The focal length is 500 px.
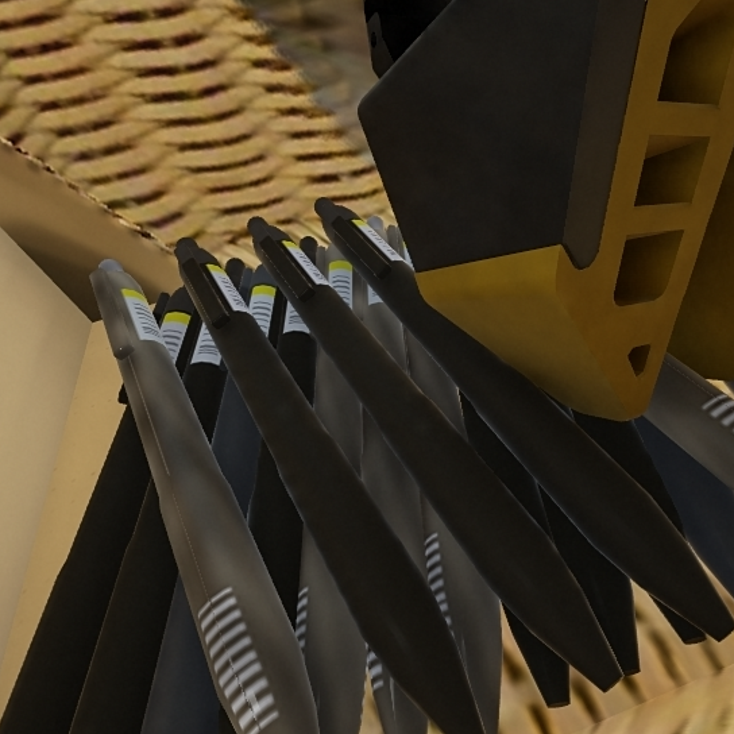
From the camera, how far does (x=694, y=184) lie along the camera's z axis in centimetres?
5.8

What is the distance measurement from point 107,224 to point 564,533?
0.150 meters

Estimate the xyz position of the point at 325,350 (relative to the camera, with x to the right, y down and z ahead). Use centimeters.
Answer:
(-0.8, -0.3, 10.8)

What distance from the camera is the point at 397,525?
8.2 centimetres

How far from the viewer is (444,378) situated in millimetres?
104

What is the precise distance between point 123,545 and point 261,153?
116 mm

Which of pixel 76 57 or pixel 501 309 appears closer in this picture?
pixel 501 309

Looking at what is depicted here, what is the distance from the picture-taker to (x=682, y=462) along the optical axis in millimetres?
79

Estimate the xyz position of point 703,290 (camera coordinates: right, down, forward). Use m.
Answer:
(0.064, -0.014, 0.089)

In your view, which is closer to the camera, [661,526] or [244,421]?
[661,526]

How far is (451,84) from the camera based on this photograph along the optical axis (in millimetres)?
65

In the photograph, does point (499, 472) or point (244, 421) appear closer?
point (499, 472)

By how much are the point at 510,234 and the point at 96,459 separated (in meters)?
0.107

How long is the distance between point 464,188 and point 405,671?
62 millimetres

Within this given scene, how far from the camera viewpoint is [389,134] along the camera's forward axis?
0.275 ft

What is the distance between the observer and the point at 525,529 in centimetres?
6.6

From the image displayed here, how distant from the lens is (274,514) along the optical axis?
0.089 meters

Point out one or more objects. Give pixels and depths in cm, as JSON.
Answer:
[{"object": "black pen", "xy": [355, 536], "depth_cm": 7.1}]
